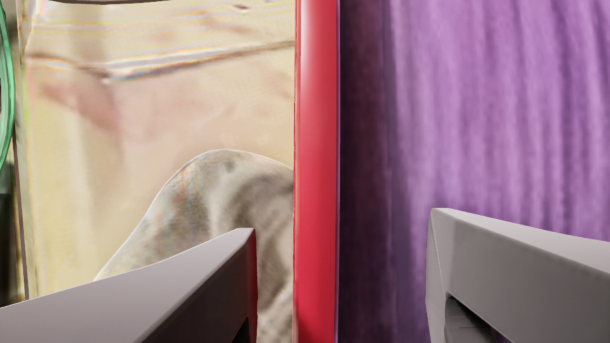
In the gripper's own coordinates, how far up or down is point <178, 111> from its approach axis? You'd move 0.046 meters down.
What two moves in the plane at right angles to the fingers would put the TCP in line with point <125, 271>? 0.062 meters to the left and 0.066 meters down.
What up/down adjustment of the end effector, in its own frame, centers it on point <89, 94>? Go 0.040 meters down.
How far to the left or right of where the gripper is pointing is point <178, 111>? Best guess: 0.061 meters to the left.
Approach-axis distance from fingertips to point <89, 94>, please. 0.212 meters along the approach axis.
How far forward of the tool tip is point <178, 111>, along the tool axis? Approximately 0.208 meters.
